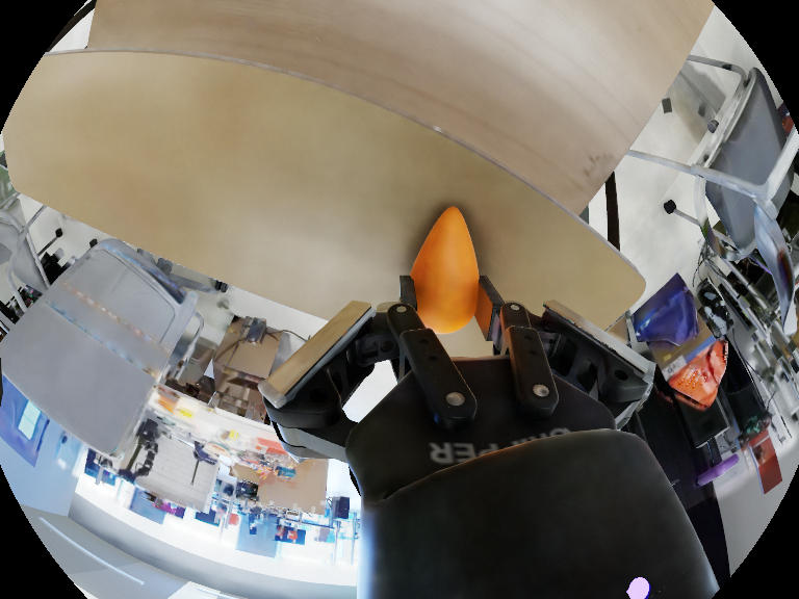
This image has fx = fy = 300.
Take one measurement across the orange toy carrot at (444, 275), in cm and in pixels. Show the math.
Physical size ≈ 6.0 cm
Opposite edges: (434, 223), (455, 331)
Size in pixels = √((455 - 434)² + (331 - 223)²) = 110 px
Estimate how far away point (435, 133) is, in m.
0.121
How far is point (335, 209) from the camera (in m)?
0.151
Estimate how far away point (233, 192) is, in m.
0.142
